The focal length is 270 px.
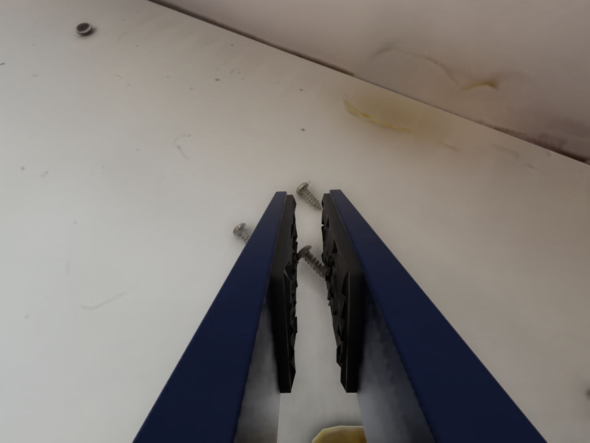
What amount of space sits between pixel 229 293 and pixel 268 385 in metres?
0.013

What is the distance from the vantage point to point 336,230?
0.184 ft

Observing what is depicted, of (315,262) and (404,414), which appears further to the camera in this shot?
(315,262)

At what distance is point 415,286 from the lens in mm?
35

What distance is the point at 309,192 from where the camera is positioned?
4.76 inches

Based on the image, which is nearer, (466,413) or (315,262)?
(466,413)

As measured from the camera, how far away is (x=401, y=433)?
0.025 meters

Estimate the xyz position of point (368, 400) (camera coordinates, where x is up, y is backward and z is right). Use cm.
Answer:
(-2.6, -3.9, 1.1)

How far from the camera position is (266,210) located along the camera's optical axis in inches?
2.73

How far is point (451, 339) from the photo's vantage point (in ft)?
0.086

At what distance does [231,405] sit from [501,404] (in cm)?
2.1

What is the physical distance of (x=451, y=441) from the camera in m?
0.018

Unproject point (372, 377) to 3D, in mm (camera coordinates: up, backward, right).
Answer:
(-21, -36, 10)

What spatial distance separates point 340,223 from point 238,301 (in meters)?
0.033

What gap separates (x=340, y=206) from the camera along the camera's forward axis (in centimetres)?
7.0
